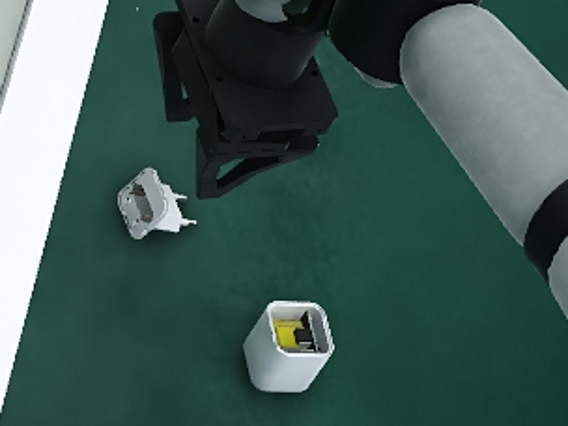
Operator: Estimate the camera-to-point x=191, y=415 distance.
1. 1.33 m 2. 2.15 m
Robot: 1
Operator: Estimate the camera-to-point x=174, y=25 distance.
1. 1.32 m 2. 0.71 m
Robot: 1
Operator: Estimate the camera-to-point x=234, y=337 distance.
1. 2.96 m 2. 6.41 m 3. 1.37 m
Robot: 3
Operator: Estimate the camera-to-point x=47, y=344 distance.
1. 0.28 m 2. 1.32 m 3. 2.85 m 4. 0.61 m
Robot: 2
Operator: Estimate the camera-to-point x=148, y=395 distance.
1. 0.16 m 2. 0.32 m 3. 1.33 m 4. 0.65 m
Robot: 3
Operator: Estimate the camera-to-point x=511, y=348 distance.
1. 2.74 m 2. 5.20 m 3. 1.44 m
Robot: 3
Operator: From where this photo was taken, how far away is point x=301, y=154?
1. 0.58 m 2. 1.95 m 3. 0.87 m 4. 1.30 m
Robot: 4
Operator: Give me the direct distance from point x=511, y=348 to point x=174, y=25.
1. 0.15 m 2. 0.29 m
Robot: 2
